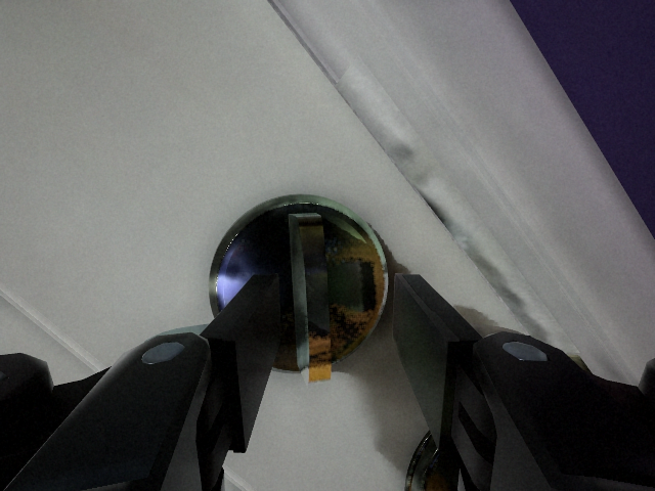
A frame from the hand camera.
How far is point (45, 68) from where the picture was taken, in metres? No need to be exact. Its depth is about 0.08 m.
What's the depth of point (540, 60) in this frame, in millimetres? Close to 88 mm.
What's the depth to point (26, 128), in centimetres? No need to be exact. Point (26, 128) sits about 8 cm away.
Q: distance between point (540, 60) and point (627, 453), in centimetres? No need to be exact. They're about 11 cm apart.
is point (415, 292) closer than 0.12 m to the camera Yes
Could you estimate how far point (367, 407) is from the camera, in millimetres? 107 mm, roughly.
